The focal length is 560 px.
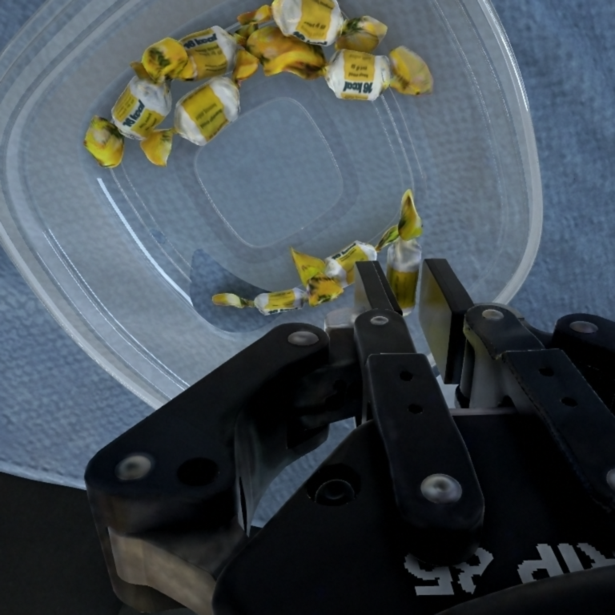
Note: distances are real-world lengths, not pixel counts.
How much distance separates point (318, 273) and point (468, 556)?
185 mm

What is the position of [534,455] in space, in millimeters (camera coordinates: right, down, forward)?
(36, 24, 89)

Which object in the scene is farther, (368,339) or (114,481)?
(368,339)

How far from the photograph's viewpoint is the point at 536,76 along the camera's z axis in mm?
239

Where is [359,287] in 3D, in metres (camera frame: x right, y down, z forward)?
(0.015, -0.006, 0.159)

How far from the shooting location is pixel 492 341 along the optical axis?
0.12m

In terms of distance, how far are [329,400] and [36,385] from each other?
19.1cm

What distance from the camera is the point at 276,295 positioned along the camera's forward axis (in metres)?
0.26

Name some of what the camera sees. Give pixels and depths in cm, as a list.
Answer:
- yellow wrapped candies (355, 34): 21.2 cm
- yellow wrapped candy (410, 258): 16.5 cm

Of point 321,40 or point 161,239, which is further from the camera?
point 161,239

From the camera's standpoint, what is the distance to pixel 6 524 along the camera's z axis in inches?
11.64

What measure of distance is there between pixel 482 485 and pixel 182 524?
4.6cm

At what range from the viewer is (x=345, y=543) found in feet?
0.25

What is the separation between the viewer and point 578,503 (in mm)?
76

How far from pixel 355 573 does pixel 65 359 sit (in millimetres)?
220

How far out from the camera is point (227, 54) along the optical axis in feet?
0.66

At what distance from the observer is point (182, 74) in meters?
0.20

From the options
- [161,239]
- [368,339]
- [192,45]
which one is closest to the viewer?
[368,339]
